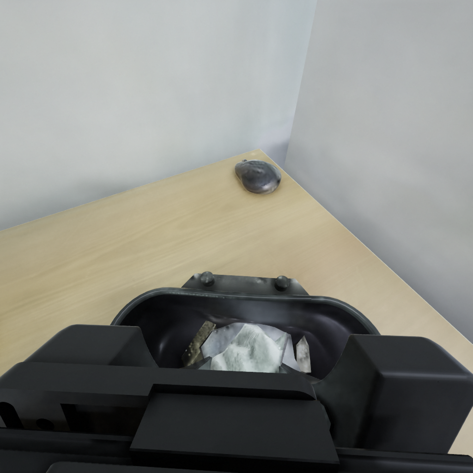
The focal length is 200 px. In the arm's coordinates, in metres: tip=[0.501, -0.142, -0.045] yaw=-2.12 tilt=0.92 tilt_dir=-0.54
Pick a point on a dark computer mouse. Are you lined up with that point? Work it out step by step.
Dark computer mouse: pixel (267, 181)
Spot straight below the gripper: (241, 365)
Error right in the image: about 0.048 m
Error up in the image: about 0.345 m
Image right, in the arm's axes = (cos(yaw), sin(yaw)) = (cos(-2.12), sin(-2.12)) = (-0.522, -0.853)
Image up, in the arm's axes = (-sin(yaw), cos(yaw)) = (0.853, -0.522)
Move = error right * image right + error up * image up = 0.048 * (-0.522, -0.853) + 0.345 * (0.853, -0.522) = (0.269, -0.221) m
Target = tip + move = (0.501, -0.142) + (0.269, -0.221) = (0.770, -0.363) m
Distance to move = sqrt(0.269^2 + (-0.221)^2) = 0.348 m
Lined up (within 0.02 m)? 0.348 >= 0.02, so no
